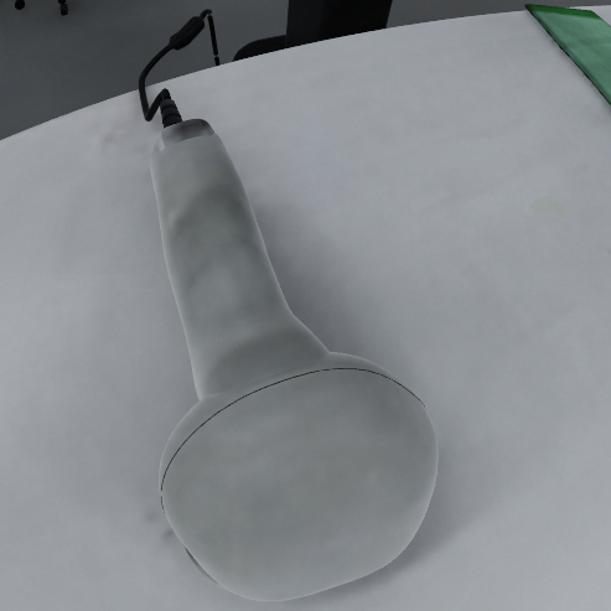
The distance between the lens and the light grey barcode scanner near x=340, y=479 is 73 millimeters.
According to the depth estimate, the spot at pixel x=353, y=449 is 72 millimeters from the camera.
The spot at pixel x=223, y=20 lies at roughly 1452 millimeters from the camera.
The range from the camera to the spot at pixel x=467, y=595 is 131 millimeters.
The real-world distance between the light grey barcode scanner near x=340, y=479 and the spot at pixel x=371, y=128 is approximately 192 millimeters.
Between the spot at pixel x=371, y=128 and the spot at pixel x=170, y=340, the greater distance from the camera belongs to the spot at pixel x=371, y=128.
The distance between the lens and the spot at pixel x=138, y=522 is 136 millimeters.
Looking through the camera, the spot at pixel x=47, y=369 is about 154 millimeters away.
